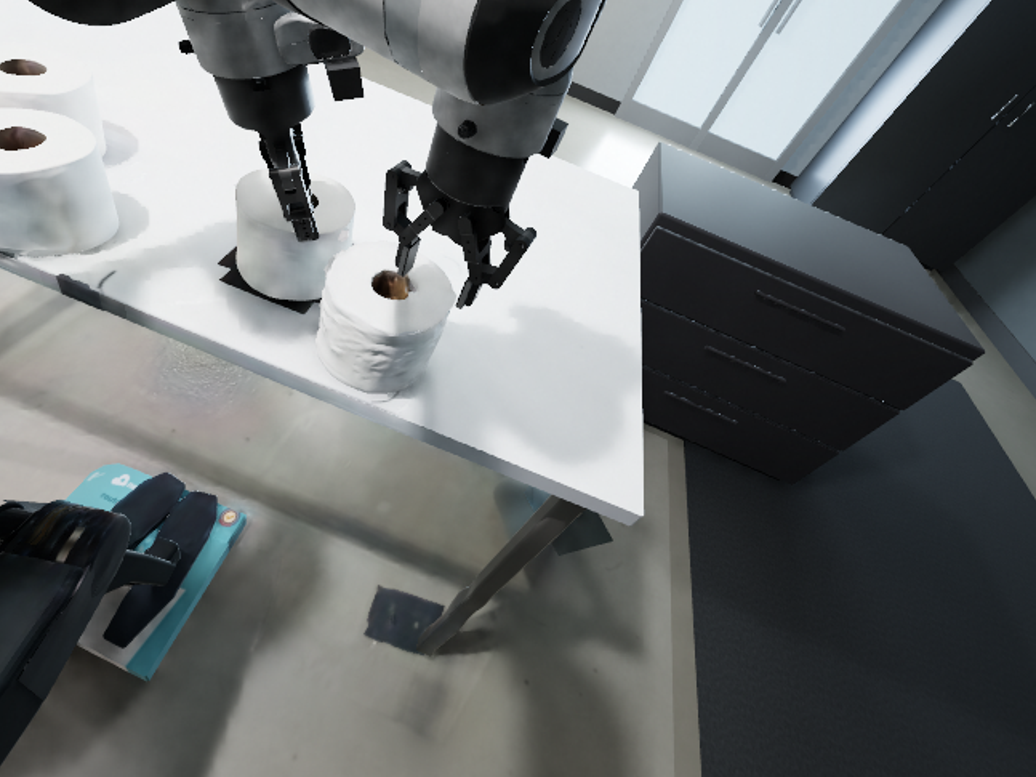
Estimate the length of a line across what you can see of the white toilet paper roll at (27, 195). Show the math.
Real size ~ 15.4 cm
Endpoints: (1, 109), (45, 255)
Size in the image = sqrt((45 - 1)**2 + (255 - 109)**2) = 152 px
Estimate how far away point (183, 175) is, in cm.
69.9
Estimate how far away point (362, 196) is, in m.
0.789
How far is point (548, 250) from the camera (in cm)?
83.5
